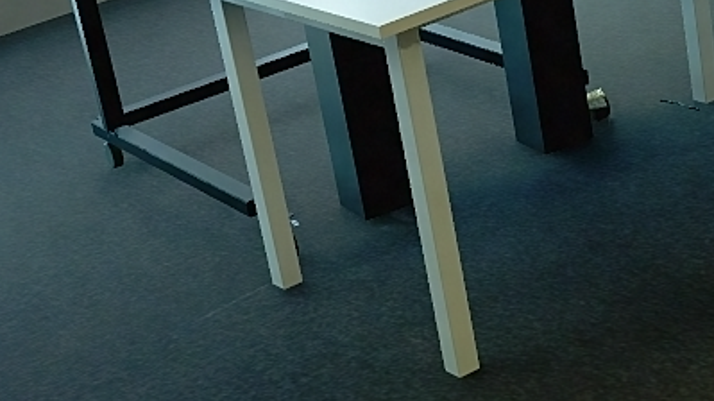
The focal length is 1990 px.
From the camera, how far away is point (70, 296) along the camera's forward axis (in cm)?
460.0

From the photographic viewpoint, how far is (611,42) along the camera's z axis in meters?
5.560

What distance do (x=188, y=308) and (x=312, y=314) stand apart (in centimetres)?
31.1

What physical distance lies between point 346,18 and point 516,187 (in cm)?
119.5

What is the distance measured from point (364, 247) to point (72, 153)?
1.284 meters

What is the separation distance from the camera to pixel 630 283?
4.118 meters

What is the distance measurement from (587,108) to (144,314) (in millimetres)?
1230

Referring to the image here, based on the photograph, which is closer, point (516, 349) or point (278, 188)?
point (516, 349)

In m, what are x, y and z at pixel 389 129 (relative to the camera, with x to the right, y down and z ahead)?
(0.075, -0.165, 4.650)

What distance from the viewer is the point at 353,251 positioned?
4.538 meters

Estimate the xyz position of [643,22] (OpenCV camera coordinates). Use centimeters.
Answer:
(81.8, -50.9, 566.8)

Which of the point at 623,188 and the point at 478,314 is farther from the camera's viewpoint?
the point at 623,188

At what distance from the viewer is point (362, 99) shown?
4.597 metres

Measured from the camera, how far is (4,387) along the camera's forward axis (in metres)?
4.216

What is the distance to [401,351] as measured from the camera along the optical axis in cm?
402.5

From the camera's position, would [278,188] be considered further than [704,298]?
Yes

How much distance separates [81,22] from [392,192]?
3.272 ft

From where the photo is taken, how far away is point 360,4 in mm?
3683

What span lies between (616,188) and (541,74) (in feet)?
1.240

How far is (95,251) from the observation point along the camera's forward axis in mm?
4825

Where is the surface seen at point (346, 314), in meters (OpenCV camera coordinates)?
(-0.023, 0.242, 4.238)
